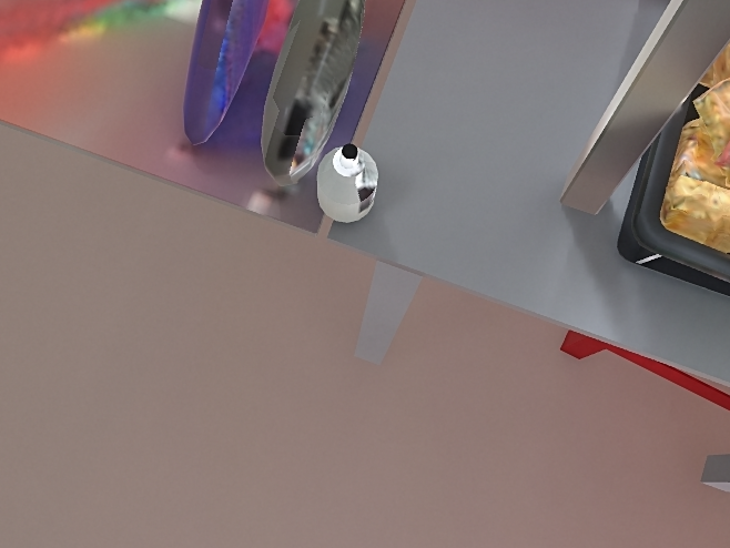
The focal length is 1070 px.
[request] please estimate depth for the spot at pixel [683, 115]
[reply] around 78.2 centimeters
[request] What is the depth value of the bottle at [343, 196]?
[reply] around 78.7 centimeters
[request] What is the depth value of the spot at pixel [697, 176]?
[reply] around 77.9 centimeters
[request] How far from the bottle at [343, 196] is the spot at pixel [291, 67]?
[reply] around 10.2 centimeters
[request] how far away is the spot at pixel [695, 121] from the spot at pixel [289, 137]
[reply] around 31.2 centimeters
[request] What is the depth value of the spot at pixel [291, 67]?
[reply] around 76.3 centimeters
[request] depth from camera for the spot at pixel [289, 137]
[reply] around 76.6 centimeters
